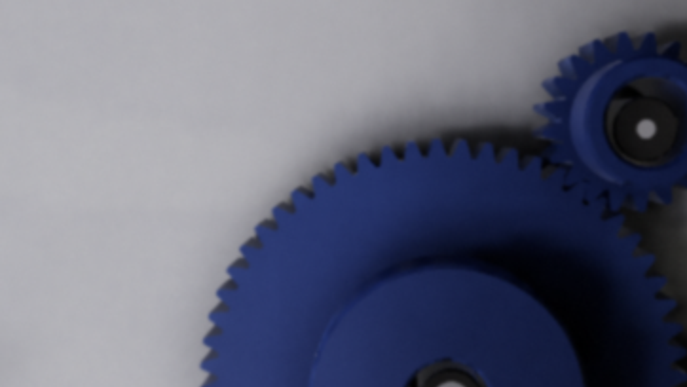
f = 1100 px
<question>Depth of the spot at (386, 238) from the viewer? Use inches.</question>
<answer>From where the picture was taken, the spot at (386, 238) is about 5.5 inches away.</answer>
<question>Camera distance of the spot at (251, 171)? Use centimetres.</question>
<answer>The z-distance from the camera to the spot at (251, 171) is 14.9 centimetres.</answer>
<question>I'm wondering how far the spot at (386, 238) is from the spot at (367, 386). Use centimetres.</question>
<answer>distance from the spot at (367, 386) to the spot at (386, 238) is roughly 2.0 centimetres</answer>
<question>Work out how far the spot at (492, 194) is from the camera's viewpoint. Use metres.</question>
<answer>The estimated depth of the spot at (492, 194) from the camera is 0.138 metres.</answer>
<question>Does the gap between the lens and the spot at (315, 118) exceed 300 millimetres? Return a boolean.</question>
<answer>false</answer>
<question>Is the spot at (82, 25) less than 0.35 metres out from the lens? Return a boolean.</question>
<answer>true</answer>
